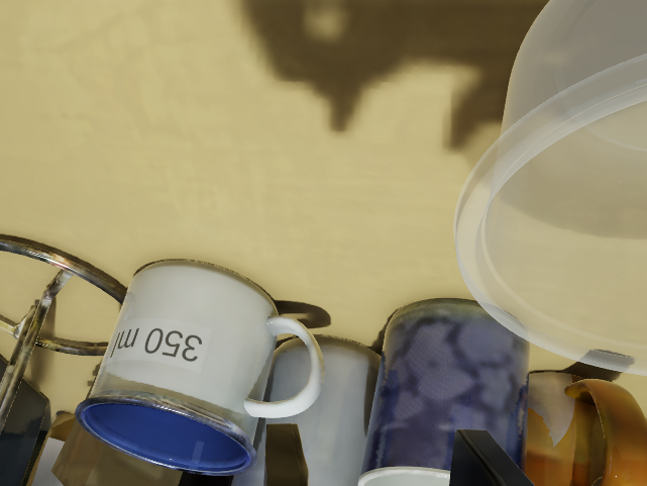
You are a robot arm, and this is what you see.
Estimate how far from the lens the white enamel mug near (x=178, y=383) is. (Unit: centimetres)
That's 36 centimetres.
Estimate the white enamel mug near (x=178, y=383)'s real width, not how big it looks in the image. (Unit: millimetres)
It's about 106 millimetres across.
